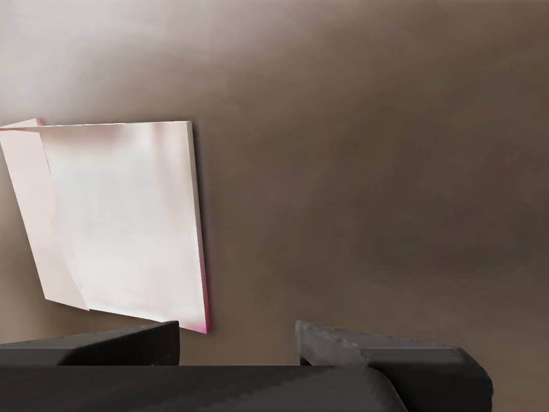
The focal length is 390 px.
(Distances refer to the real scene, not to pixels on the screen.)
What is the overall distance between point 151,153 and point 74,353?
14.8cm

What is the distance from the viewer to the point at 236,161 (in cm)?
18.3

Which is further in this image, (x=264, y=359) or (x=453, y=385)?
(x=264, y=359)

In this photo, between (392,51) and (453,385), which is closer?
(453,385)

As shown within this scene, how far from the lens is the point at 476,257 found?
0.148m

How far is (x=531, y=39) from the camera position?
0.400 feet

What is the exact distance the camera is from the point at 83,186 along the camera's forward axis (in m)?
0.232

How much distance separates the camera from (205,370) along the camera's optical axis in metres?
0.058

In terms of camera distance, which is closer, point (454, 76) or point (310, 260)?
point (454, 76)

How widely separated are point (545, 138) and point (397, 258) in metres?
0.065

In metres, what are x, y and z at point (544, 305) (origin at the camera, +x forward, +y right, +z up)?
(0.143, 0.096, -0.035)

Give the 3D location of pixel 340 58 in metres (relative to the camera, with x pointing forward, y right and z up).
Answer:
(0.148, 0.025, 0.056)

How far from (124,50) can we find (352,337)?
17.9 cm

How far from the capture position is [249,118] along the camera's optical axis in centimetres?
17.3

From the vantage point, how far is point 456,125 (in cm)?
13.8

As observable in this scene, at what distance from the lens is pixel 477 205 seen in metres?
0.142

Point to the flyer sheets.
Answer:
[107,225]
